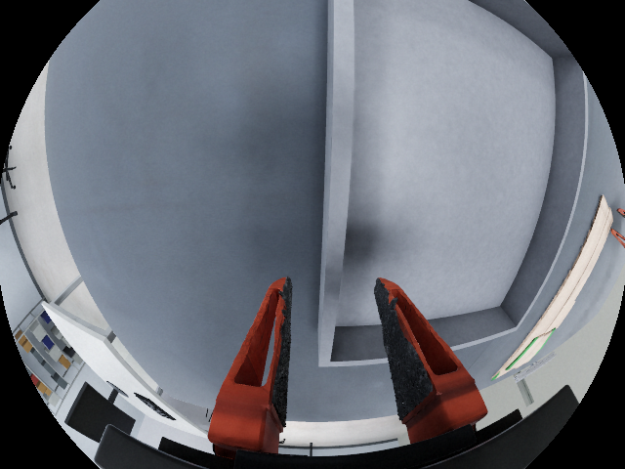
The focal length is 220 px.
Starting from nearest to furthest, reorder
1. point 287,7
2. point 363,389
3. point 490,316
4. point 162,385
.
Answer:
point 287,7
point 490,316
point 363,389
point 162,385

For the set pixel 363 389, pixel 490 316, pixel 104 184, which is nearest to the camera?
pixel 104 184

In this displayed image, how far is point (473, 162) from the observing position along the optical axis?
0.110m

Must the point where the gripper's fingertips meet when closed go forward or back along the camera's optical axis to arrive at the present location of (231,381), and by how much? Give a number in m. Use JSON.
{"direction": "back", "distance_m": 0.059}

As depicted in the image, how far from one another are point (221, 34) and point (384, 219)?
153 mm

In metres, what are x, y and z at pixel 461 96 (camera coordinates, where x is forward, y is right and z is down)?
(0.092, 0.091, -0.084)

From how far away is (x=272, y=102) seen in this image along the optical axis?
4.06 inches

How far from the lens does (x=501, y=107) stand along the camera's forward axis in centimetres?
9.1

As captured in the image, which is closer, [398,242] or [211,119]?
[211,119]

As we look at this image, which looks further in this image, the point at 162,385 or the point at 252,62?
the point at 162,385

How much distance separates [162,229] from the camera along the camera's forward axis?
13.7 cm

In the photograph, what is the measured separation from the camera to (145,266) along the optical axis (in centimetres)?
15.2

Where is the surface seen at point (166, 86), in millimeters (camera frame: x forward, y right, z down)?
(93, -92, -94)

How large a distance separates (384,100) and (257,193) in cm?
9.1

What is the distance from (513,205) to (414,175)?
0.102 m

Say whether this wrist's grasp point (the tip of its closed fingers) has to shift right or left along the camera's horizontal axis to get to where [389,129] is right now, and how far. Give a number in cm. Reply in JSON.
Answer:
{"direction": "right", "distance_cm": 3.1}

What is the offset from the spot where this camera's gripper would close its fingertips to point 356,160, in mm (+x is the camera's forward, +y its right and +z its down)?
(10, 14, -69)

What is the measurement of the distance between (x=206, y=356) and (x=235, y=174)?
0.214 meters

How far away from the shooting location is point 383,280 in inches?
3.86

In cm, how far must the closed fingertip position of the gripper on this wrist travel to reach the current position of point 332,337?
4.2

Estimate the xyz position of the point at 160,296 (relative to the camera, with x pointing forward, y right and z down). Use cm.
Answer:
(16.7, -14.5, 5.9)

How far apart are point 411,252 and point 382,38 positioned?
0.136 meters

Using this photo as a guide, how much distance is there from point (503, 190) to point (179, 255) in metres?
0.253

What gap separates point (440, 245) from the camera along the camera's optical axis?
0.448 feet

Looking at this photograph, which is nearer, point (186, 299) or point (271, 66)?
point (271, 66)

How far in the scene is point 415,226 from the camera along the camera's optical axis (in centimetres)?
13.0

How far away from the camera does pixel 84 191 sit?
0.119 m
